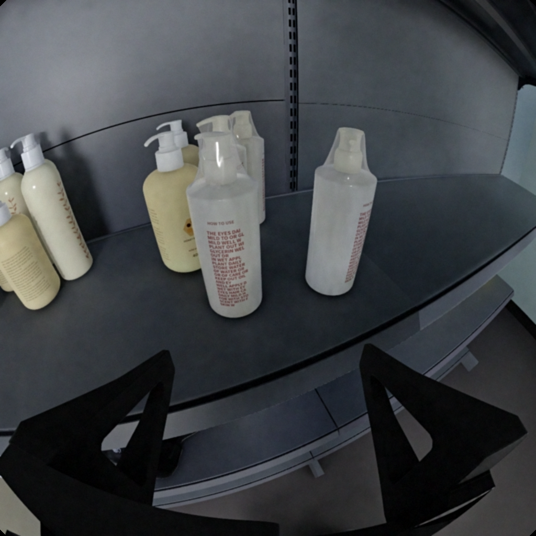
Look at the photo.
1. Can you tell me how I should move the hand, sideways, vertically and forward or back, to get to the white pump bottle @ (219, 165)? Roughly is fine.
left: 3 centimeters, up: 8 centimeters and forward: 10 centimeters
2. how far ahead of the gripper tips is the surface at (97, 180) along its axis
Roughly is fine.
28 centimeters
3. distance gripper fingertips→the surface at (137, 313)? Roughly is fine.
21 centimeters
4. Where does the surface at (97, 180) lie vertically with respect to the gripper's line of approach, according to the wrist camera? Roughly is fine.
up: 7 centimeters
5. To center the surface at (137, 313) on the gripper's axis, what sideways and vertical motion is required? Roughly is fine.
left: 15 centimeters and down: 7 centimeters
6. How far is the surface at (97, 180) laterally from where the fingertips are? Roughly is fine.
left: 28 centimeters
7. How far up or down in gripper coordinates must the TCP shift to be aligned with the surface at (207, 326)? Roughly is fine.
down: 8 centimeters
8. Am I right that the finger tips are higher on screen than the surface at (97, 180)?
no
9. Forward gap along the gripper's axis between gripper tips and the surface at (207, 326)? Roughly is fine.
12 centimeters
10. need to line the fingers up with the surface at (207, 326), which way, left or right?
left
